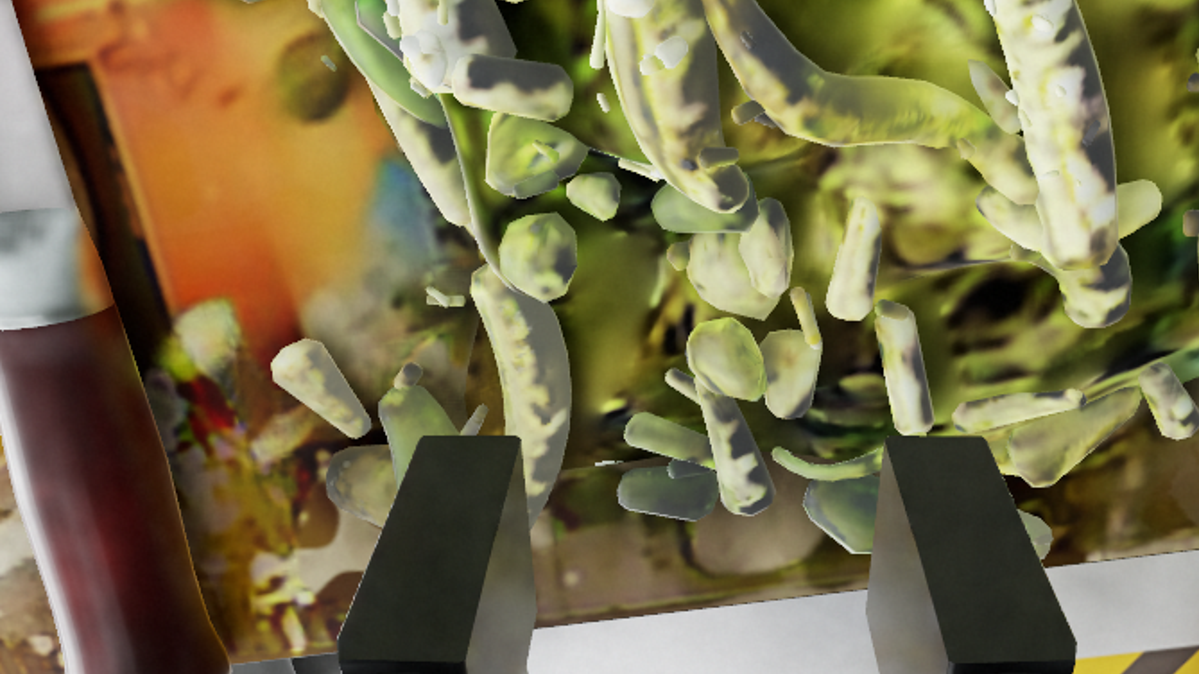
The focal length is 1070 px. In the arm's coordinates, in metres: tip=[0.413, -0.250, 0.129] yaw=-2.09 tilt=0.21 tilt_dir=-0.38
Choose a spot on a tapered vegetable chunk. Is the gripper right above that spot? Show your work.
Tapered vegetable chunk: at (318, 377)
Going straight down, the gripper lands at: (714, 200)
Gap right in the image ≈ -0.093 m
Gap up in the image ≈ -0.051 m
Image right, in the arm's axes = (cos(yaw), sin(yaw)) = (cos(-2.09), sin(-2.09)) = (-0.496, -0.868)
Image up, in the arm's axes = (-sin(yaw), cos(yaw)) = (0.868, -0.496)
Move = gap right * image right + gap up * image up = -0.093 * (-0.496, -0.868) + (-0.051) * (0.868, -0.496) = (0.002, 0.106) m
Goal = tip + move = (0.413, -0.250) + (0.002, 0.106) = (0.415, -0.144) m
Distance to move = sqrt(0.002^2 + 0.106^2) = 0.106 m
Lined up (within 0.02 m)? 0.106 >= 0.02, so no
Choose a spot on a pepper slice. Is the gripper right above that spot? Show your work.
Pepper slice: at (357, 493)
Going straight down, the gripper lands at: (714, 200)
Gap right in the image ≈ -0.086 m
Gap up in the image ≈ -0.081 m
Image right, in the arm's axes = (cos(yaw), sin(yaw)) = (cos(-2.09), sin(-2.09)) = (-0.496, -0.868)
Image up, in the arm's axes = (-sin(yaw), cos(yaw)) = (0.868, -0.496)
Move = gap right * image right + gap up * image up = -0.086 * (-0.496, -0.868) + (-0.081) * (0.868, -0.496) = (-0.028, 0.115) m
Goal = tip + move = (0.413, -0.250) + (-0.028, 0.115) = (0.385, -0.135) m
Distance to move = sqrt((-0.028)^2 + 0.115^2) = 0.118 m
Lined up (within 0.02 m)? 0.118 >= 0.02, so no
